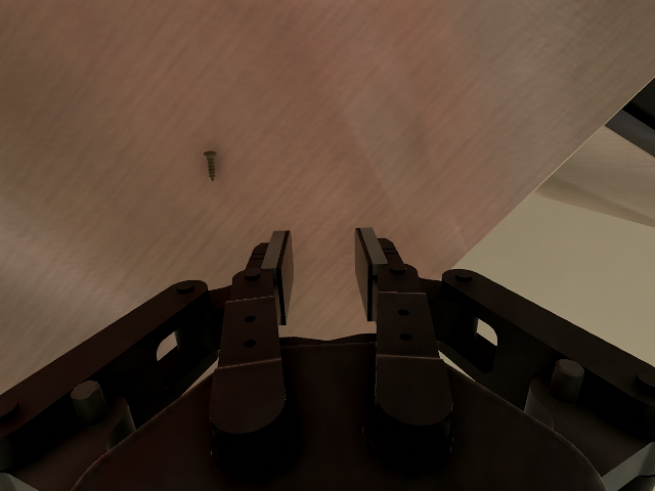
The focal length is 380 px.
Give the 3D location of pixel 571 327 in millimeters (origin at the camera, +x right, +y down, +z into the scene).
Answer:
(56, 19, 87)

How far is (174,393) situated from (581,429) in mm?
94

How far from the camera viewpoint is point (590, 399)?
0.076 meters

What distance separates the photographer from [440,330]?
0.113 m

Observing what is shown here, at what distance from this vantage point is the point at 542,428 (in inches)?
2.55

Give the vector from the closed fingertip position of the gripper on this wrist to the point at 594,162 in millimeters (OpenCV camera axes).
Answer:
(293, -96, 263)

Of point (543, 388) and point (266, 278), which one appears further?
point (266, 278)

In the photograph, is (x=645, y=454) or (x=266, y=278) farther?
(x=266, y=278)

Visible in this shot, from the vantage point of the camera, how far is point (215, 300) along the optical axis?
113 millimetres

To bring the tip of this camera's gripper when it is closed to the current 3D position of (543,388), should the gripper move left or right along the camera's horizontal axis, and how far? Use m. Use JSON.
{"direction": "right", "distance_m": 0.047}

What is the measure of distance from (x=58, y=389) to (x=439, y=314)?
0.093 m

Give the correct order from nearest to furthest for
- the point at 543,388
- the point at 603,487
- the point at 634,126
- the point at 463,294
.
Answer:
the point at 603,487 → the point at 543,388 → the point at 463,294 → the point at 634,126

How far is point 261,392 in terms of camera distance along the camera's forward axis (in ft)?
0.204

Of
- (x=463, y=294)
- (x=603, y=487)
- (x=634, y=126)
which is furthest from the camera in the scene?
(x=634, y=126)

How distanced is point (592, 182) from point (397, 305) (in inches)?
21.39

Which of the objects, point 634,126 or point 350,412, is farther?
point 634,126

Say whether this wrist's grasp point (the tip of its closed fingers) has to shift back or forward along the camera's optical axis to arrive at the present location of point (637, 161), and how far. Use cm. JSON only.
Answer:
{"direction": "forward", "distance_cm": 19.4}

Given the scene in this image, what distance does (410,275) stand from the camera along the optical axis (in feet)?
0.370

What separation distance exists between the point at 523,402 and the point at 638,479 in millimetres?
23

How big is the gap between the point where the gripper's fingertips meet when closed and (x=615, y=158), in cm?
36.6

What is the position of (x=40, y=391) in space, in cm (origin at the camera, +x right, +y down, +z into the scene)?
(-5.6, 2.8, 7.5)

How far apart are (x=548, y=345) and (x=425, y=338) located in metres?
0.028

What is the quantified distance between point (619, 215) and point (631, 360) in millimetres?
679

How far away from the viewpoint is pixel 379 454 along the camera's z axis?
0.060 m

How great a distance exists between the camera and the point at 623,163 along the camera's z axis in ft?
1.222

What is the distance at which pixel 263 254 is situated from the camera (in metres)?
0.143

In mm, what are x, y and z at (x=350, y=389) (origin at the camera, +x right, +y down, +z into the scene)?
(4, 28, 74)
